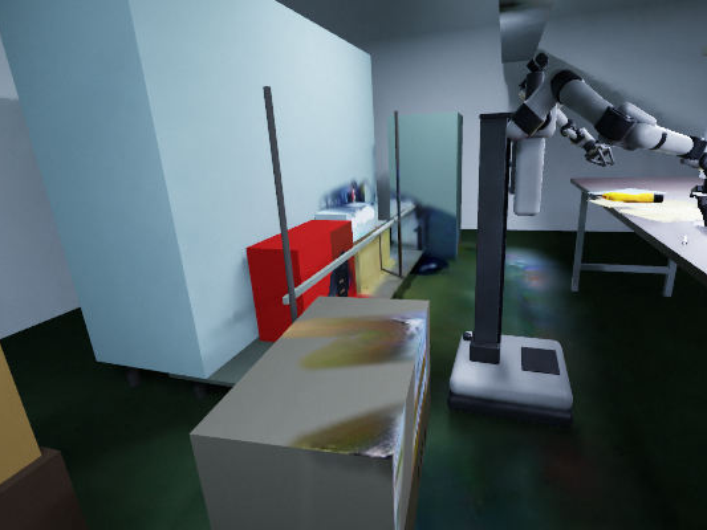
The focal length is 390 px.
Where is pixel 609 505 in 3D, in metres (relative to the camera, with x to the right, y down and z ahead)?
(0.819, 0.771, 1.209)

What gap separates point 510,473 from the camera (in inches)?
53.66

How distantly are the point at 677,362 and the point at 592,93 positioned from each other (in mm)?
1602

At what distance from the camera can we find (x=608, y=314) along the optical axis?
2.462 meters

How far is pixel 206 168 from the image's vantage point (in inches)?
67.58

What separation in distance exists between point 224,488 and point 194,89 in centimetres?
146.6

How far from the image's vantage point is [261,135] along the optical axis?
2.072m

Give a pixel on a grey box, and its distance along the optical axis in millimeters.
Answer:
(324, 428), 787 millimeters

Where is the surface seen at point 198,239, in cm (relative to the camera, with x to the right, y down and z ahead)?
(-64.5, -10.8, 169.4)

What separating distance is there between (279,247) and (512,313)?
64.16 inches

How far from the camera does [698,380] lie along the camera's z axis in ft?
5.748

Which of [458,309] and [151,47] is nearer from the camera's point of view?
[151,47]

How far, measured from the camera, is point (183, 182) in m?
1.606

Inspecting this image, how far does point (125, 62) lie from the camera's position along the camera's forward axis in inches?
56.29

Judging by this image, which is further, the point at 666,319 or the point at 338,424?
the point at 666,319

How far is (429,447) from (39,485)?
117.7 cm

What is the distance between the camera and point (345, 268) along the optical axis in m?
2.391

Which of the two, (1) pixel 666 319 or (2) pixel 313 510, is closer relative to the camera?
(2) pixel 313 510
